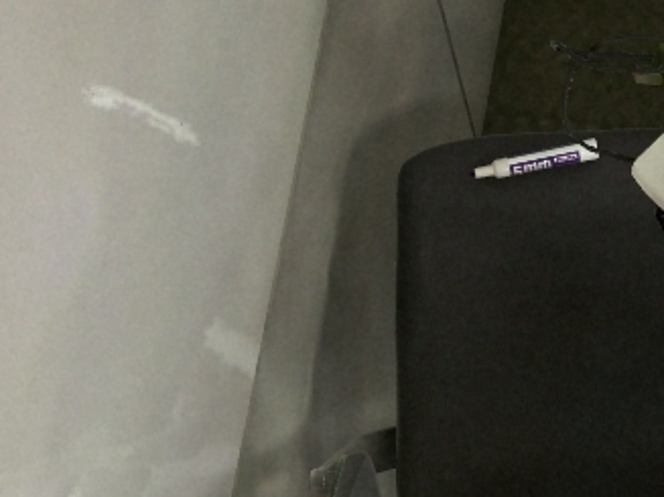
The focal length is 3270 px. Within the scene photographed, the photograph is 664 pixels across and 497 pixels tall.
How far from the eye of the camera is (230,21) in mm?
2479

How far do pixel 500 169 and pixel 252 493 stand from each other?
377 mm

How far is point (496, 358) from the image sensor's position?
9.369 feet

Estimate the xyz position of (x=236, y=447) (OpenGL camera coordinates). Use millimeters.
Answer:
(-78, -163, -2689)

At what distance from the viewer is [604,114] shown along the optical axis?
3759mm

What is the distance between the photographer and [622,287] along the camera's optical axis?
2.869 m

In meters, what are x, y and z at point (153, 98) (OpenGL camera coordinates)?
(-0.124, 0.104, -2.284)

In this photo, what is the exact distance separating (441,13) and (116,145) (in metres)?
1.268

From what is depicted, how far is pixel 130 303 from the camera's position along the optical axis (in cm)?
229.5

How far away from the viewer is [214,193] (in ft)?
8.175

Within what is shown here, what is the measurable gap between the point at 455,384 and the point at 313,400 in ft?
0.607

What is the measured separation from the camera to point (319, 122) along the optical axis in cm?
287.3

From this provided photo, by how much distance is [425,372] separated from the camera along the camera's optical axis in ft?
9.370

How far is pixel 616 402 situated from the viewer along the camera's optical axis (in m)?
2.832

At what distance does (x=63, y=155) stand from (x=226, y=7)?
0.402 meters

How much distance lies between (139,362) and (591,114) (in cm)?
150.8

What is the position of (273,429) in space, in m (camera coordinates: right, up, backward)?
(-0.051, -0.156, -2.824)
